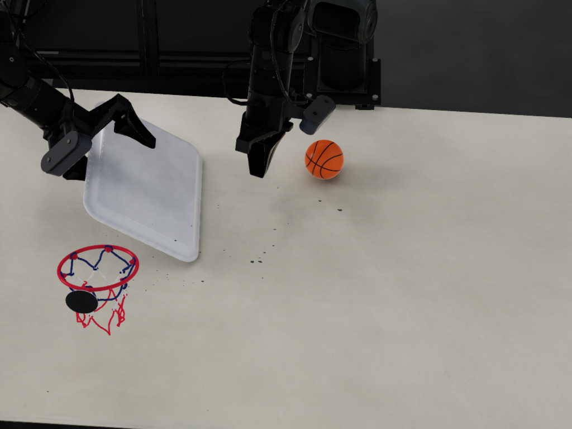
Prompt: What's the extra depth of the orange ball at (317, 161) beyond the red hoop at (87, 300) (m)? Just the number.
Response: 0.49

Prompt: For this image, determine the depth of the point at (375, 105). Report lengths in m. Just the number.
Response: 4.15

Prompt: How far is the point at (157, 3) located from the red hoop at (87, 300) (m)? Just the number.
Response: 1.00

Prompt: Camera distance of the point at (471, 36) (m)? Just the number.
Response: 4.34

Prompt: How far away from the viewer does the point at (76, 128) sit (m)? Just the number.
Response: 2.60

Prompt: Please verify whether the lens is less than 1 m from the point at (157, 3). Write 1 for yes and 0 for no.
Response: 0

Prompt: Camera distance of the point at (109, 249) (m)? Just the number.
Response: 2.41

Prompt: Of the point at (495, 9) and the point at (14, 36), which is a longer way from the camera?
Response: point at (495, 9)

